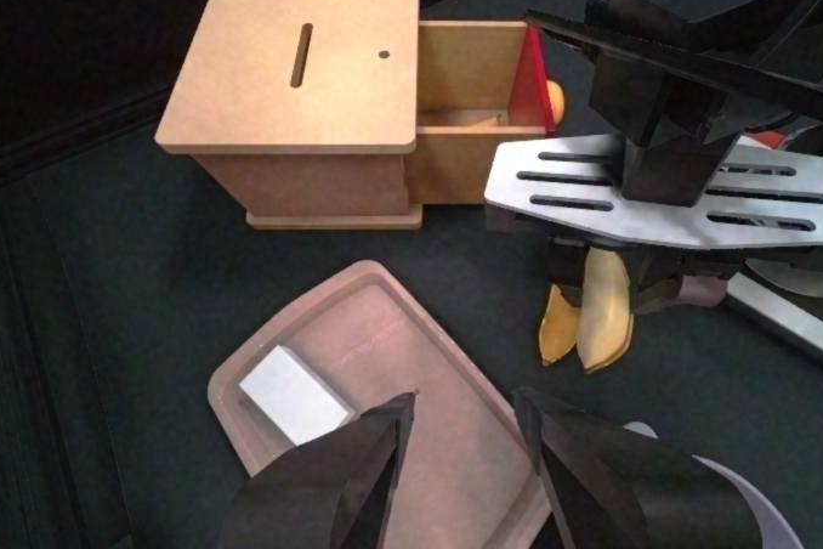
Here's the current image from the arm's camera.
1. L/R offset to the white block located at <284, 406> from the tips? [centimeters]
left: 11.2
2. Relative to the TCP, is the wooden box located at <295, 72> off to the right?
no
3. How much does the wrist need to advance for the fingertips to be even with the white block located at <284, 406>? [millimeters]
72
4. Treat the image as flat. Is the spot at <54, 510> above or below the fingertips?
below
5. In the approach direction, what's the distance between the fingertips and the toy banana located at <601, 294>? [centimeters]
9.0
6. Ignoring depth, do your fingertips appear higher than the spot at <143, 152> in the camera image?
no
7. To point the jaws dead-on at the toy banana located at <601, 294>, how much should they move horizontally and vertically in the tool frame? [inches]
right: 3.7 / up: 0.4
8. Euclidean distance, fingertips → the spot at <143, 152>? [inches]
15.1
